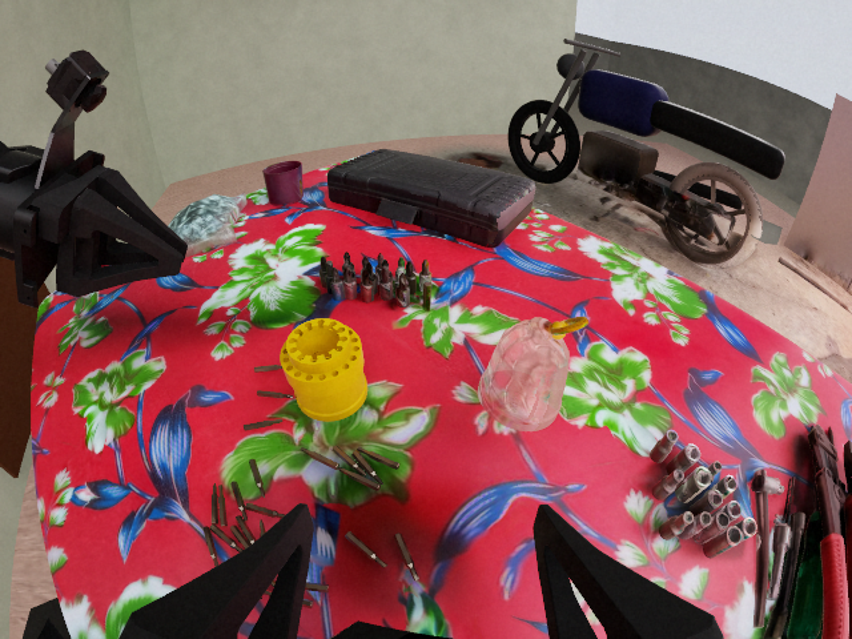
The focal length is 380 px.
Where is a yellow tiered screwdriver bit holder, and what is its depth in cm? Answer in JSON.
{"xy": [328, 378], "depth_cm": 20.4}
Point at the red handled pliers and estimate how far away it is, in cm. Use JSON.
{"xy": [820, 449], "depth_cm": 16.6}
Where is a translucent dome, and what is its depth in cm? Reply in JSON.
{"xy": [535, 346], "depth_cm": 20.1}
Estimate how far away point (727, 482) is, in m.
0.167
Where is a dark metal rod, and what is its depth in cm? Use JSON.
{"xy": [795, 521], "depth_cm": 14.2}
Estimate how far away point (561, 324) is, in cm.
20.0
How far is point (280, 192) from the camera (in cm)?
46.4
